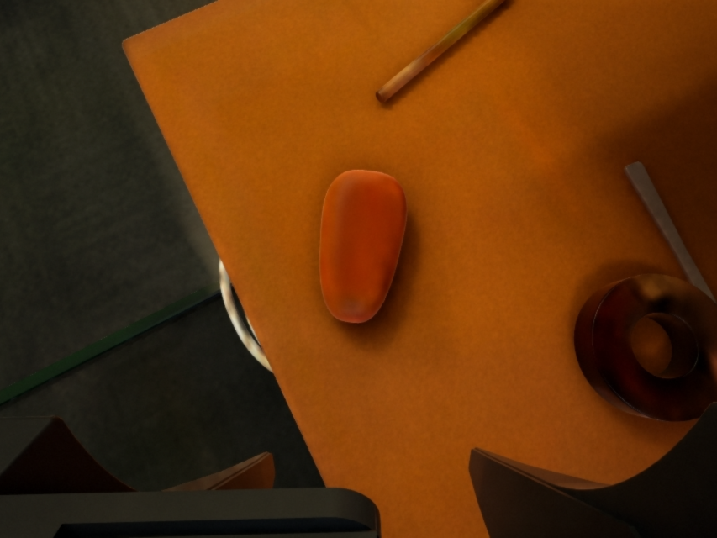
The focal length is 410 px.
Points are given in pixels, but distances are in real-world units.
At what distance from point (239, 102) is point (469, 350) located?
0.212m

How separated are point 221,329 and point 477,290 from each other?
652 mm

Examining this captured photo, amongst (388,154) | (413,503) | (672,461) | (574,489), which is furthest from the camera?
(388,154)

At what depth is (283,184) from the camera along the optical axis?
252 mm

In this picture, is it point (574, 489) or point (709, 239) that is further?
point (709, 239)

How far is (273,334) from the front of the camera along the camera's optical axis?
232 mm

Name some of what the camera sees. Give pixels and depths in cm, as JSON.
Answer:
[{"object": "grey utensil", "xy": [647, 198], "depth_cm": 24.6}, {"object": "thin brown rod", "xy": [482, 11], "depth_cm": 27.0}]

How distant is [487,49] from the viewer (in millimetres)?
272

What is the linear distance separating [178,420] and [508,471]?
0.771 m

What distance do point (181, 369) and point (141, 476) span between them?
194 mm

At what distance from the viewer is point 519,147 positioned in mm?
257

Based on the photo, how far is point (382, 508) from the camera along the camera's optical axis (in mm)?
213

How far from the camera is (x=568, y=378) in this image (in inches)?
8.90

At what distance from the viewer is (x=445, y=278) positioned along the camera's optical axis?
0.239 metres

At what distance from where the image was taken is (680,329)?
0.720ft

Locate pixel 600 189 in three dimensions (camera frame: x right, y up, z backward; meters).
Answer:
(0.150, 0.049, -0.250)

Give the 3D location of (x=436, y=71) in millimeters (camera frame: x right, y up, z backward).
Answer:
(52, 132, -269)

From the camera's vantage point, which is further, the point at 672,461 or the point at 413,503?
the point at 413,503
